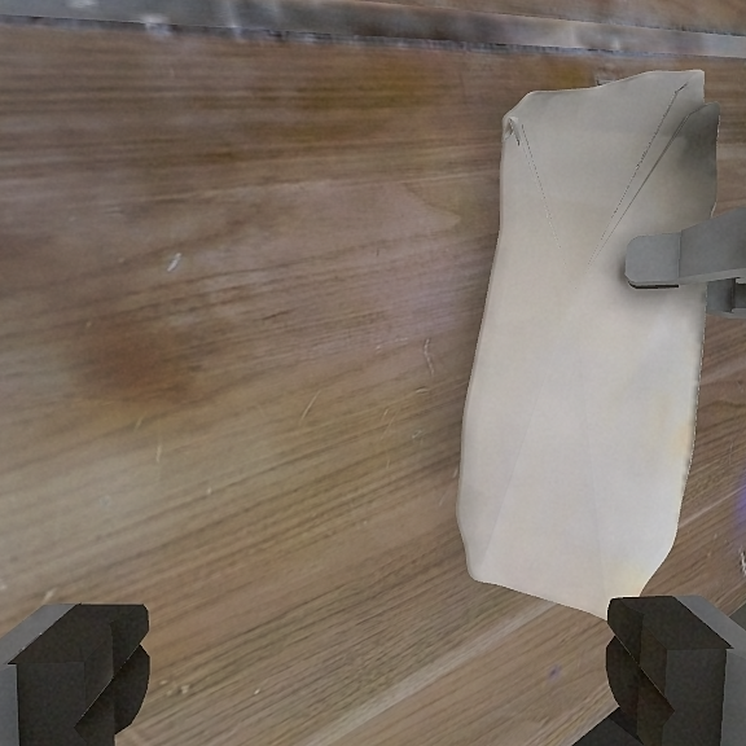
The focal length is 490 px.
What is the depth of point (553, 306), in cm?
20.5
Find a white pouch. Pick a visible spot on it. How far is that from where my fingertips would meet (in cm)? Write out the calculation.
Where the fingertips would meet: pixel (383, 634), depth ≈ 8.5 cm
White pouch: pixel (640, 148), depth ≈ 19.9 cm
Ahead = object depth − fingertip depth = 19.9 − 8.5 = 11.4 cm
Right of the fingertips ≈ 9.8 cm
Down from the fingertips ≈ -13.6 cm
Total distance = √(ahead² + right² + down²) = √(11.4² + 9.8² + (-13.6)²) = 20.3 cm
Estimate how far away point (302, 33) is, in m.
0.23
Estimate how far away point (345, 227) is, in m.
0.25
